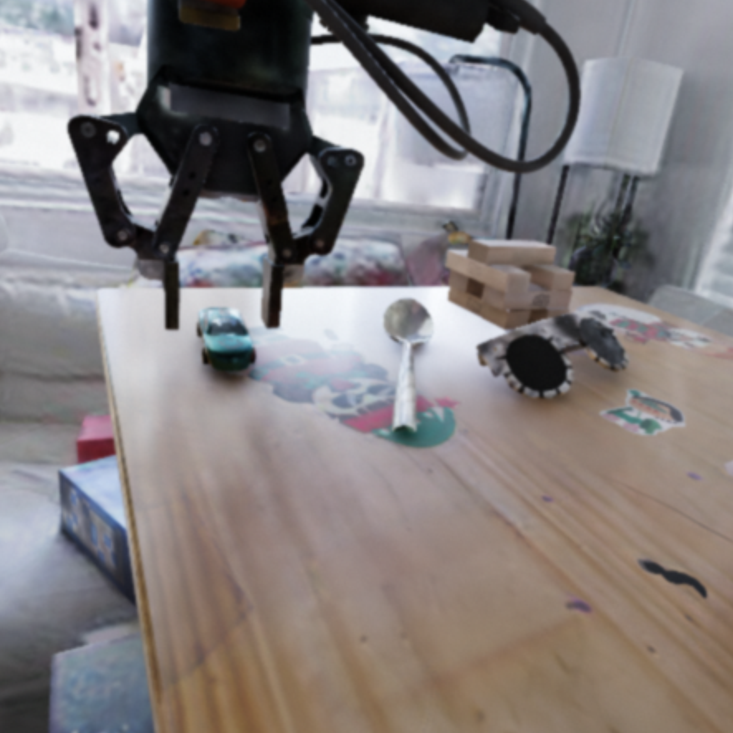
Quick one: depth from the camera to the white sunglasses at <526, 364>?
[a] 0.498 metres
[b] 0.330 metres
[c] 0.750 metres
b
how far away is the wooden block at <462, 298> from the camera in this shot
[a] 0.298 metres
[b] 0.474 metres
b
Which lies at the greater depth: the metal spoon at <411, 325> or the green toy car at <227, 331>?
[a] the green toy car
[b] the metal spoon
b
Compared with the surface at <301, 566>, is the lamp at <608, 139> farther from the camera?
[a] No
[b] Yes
b
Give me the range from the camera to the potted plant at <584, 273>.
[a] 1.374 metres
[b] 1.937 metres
b
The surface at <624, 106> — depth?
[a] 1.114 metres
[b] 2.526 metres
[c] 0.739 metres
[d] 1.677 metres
d
